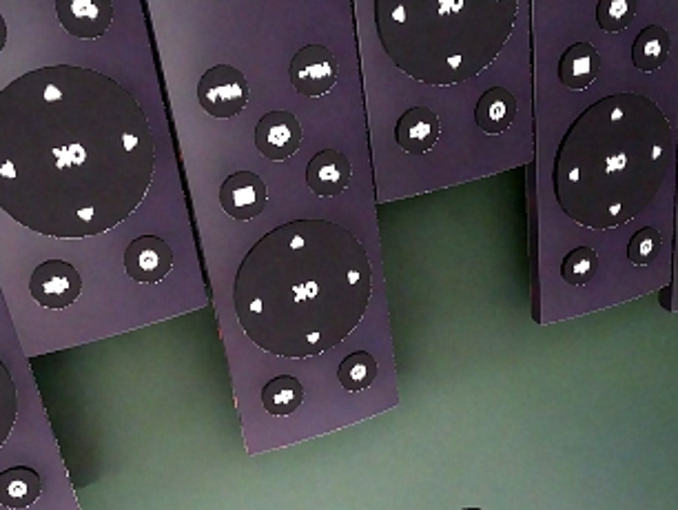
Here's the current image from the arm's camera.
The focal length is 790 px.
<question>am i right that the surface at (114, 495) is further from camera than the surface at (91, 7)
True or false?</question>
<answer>true</answer>
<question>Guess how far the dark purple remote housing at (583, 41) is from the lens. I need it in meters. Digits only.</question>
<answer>0.197</answer>
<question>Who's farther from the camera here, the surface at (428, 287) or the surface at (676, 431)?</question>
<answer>surface at (676, 431)</answer>
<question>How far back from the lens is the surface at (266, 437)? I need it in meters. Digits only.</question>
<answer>0.196</answer>
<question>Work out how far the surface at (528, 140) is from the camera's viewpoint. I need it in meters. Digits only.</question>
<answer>0.200</answer>
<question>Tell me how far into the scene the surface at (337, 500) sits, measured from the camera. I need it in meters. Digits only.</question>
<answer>0.230</answer>
